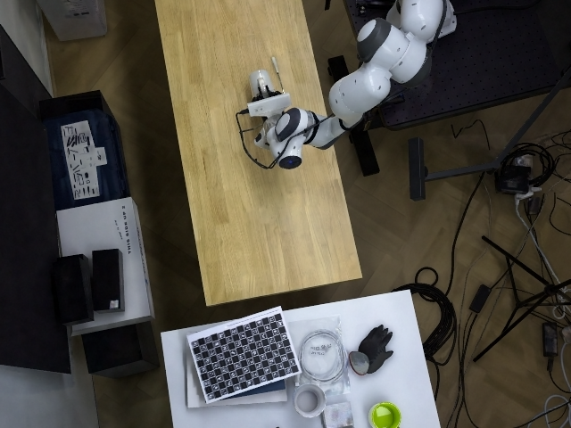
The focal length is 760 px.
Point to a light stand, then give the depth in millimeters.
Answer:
(546, 293), 2762 millimeters

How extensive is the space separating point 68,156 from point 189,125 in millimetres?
511

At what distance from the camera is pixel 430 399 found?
234.5cm

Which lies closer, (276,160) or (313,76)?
(276,160)

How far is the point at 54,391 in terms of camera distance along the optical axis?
2.462m

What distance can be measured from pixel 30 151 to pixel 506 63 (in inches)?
62.30

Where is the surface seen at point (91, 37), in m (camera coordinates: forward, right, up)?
(3.426, -0.871, 0.791)

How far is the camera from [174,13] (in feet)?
8.860

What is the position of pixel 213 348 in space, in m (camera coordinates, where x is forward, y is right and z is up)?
(2.281, -0.215, -0.401)

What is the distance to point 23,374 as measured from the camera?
218.1 cm

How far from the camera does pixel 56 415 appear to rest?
2430 mm

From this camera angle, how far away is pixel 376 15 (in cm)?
250.4

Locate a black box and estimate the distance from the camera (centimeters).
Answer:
(123, 352), 265.0 centimeters

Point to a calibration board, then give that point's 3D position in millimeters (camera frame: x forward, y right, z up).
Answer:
[244, 363], at (2275, -124, -445)

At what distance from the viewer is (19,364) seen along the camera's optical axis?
6.904 feet

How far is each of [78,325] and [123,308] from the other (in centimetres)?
16.6

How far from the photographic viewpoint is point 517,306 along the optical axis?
310.4 cm

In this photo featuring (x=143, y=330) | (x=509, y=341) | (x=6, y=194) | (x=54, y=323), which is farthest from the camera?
(x=509, y=341)

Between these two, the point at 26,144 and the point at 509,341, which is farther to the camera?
the point at 509,341

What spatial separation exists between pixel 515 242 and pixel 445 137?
537mm
